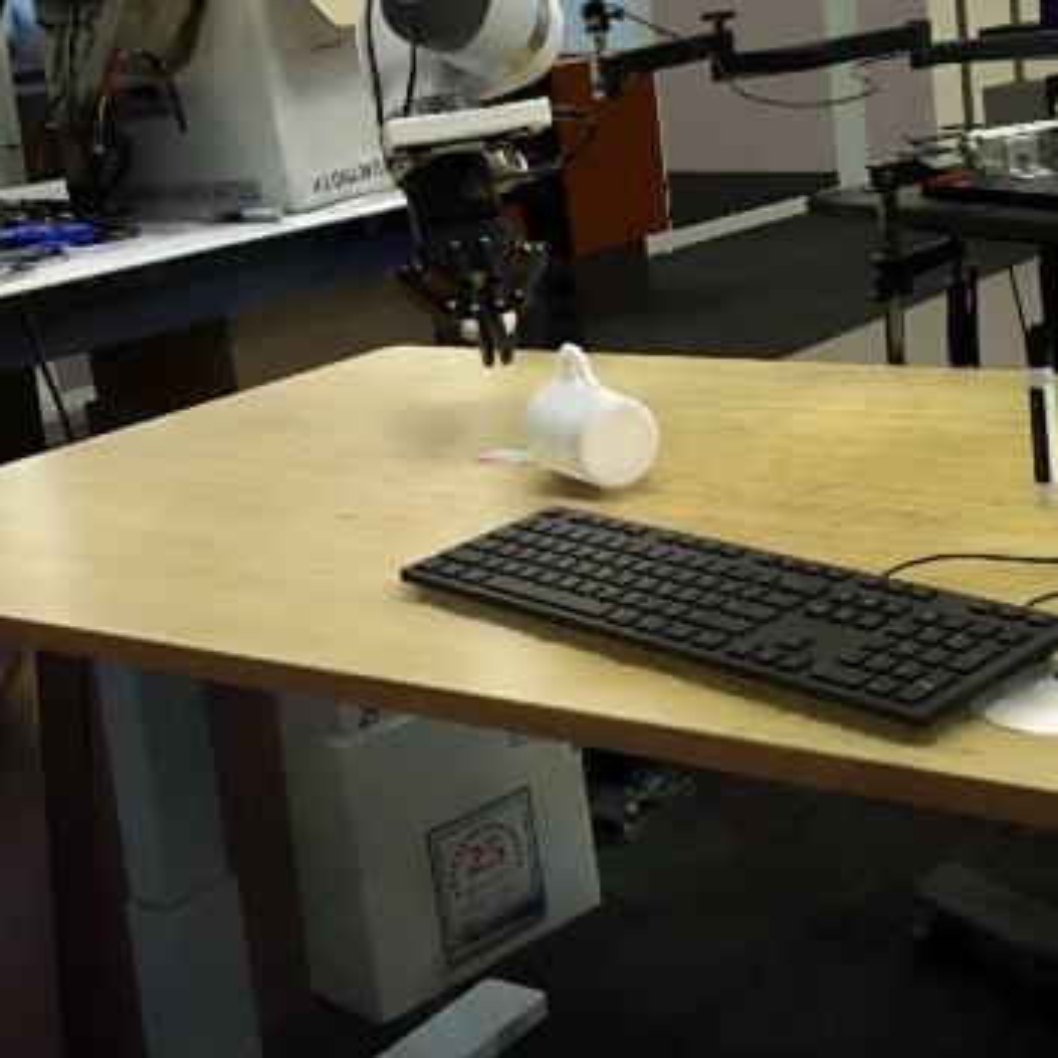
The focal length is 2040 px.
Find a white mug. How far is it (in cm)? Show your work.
Pixel: (589, 435)
Edge pixels: (536, 393), (652, 461)
Size in pixels = sqrt((652 - 536)^2 + (461 - 393)^2) = 134 px
True size ≈ 10.3 cm
Distance from the camera = focal length * true size / size in pixels = 2040 * 10.3 / 134 = 156.8 cm
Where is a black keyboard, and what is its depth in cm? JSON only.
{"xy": [821, 643], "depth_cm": 106.4}
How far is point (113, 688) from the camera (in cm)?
175.8
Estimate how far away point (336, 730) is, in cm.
219.1
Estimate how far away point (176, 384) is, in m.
2.283
